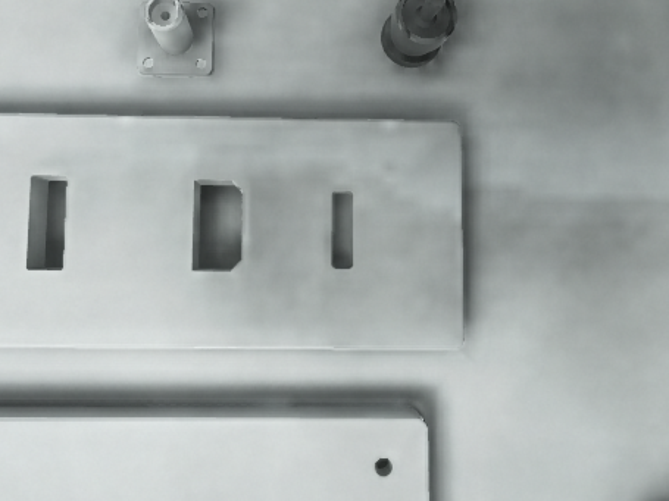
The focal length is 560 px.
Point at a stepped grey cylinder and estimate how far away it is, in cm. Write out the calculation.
Position in the image: (428, 30)
Opposite edges: (394, 9), (442, 42)
Size in pixels = √((442 − 394)² + (42 − 9)²) = 58 px
Physical size ≈ 1.3 cm
Depth = focal length × physical size ÷ size in pixels = 560 × 1.3 ÷ 58 = 12.6 cm
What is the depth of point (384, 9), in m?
0.136
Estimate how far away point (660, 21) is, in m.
0.138
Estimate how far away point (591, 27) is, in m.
0.137
